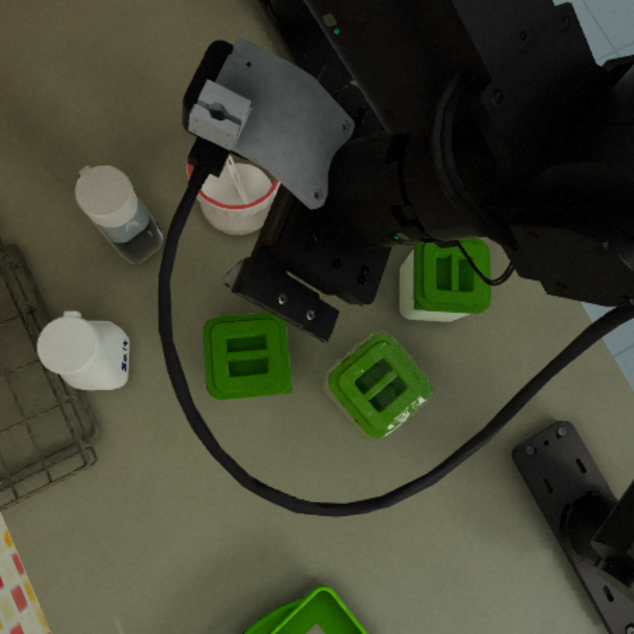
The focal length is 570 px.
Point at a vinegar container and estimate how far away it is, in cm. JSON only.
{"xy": [385, 387], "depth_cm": 48.5}
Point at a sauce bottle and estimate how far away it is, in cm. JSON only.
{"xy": [142, 225], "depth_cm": 50.2}
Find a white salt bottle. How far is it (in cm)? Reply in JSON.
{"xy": [112, 362], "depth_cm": 48.2}
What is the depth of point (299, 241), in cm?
27.7
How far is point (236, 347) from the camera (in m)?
0.493
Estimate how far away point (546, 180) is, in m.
0.170
